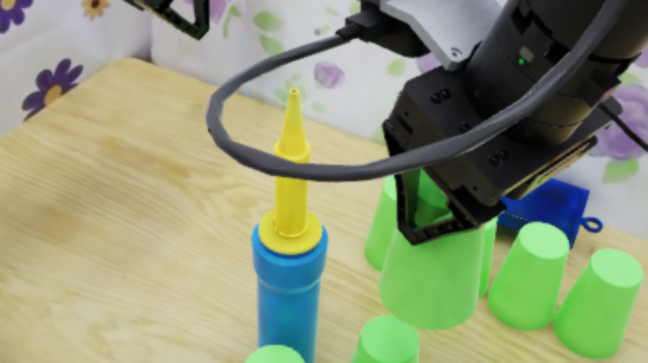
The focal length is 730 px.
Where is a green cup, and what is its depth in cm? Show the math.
Location: (443, 297)
Opposite edges: (383, 269), (479, 279)
Size in pixels = √((479 - 383)² + (279 - 269)²) = 97 px
Actual size ≈ 5.6 cm
Distance = focal length × actual size / size in pixels = 730 × 5.6 / 97 = 42.1 cm
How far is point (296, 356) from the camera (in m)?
0.509
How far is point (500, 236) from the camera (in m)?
0.736
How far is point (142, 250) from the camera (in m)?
0.683
